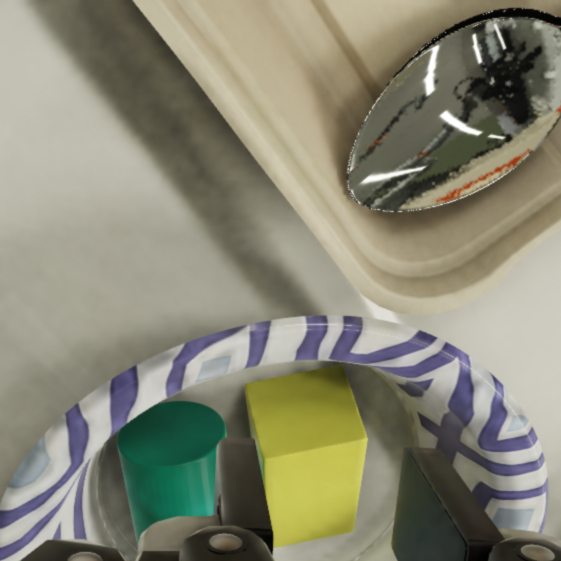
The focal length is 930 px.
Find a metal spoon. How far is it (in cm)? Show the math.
Pixel: (396, 158)
Opposite edges: (441, 39), (543, 141)
Size in the image = √((543 − 441)² + (141 − 39)²) = 144 px
True size ≈ 3.5 cm
Distance from the camera = focal length × true size / size in the image = 930 × 3.5 / 144 = 22.6 cm
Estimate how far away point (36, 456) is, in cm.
22.2
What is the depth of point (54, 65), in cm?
22.0
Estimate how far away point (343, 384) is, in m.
0.265
